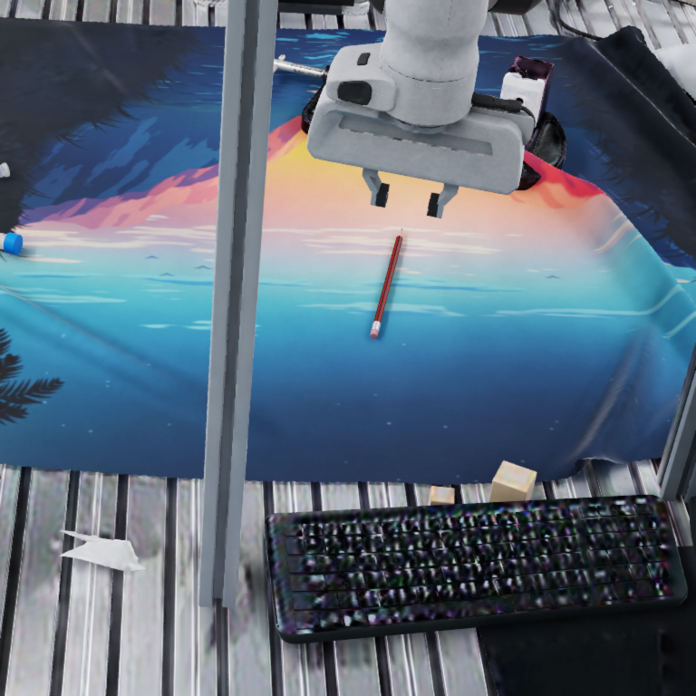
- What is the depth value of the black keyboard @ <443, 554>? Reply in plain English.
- From the lens, the black keyboard @ <443, 554> is about 1.29 m away.
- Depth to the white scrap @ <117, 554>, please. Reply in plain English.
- From where the picture was taken, the white scrap @ <117, 554> is about 1.27 m away.
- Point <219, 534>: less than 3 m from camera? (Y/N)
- Y.
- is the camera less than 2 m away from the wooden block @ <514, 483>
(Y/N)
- Y.
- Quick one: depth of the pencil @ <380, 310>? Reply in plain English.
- The depth of the pencil @ <380, 310> is 1.55 m.
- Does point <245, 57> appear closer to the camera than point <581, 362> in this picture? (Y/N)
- Y.
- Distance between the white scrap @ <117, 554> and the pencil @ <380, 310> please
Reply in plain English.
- The 3D distance between the white scrap @ <117, 554> and the pencil @ <380, 310> comes to 0.40 m.
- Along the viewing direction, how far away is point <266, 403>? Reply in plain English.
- In this image, the depth of point <266, 403> is roughly 1.44 m.
